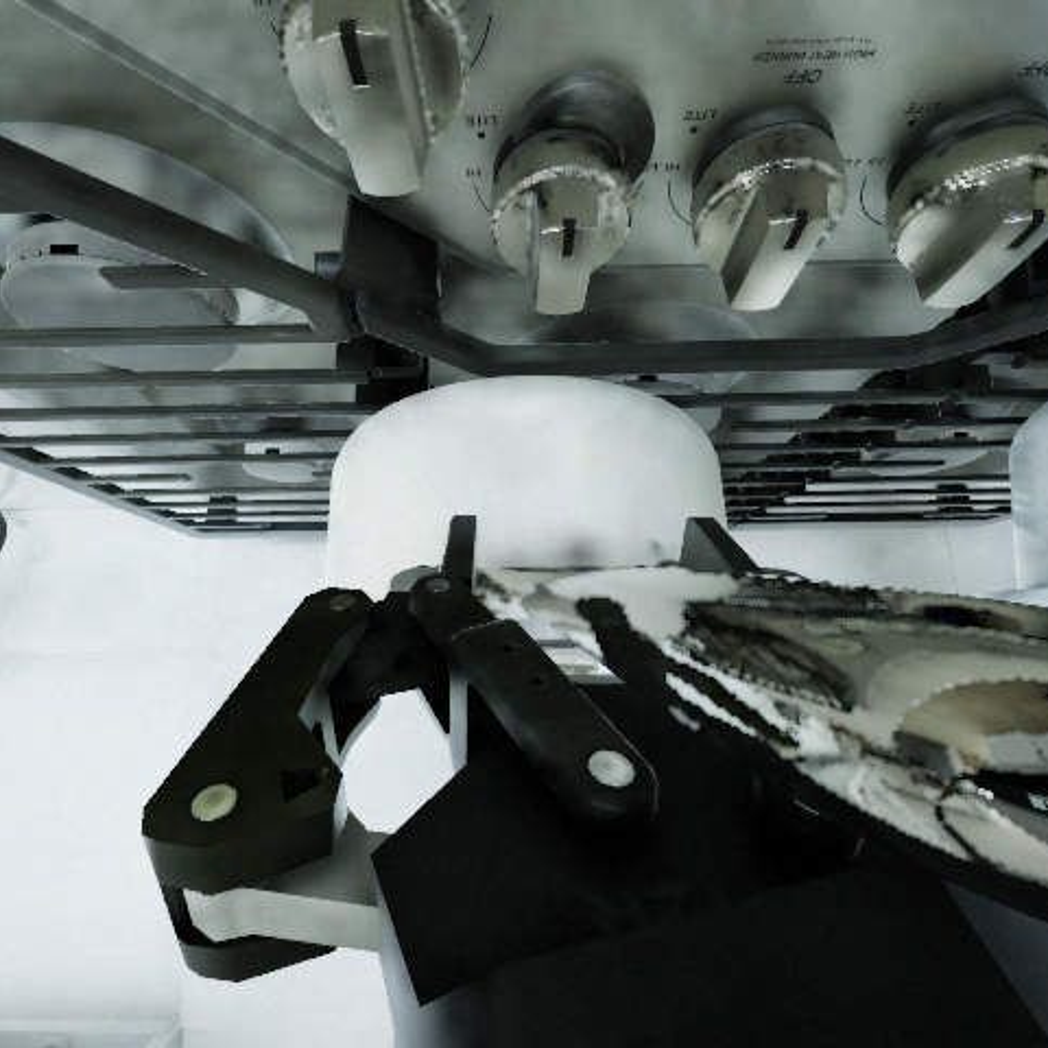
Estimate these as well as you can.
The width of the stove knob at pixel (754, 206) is 38 mm.
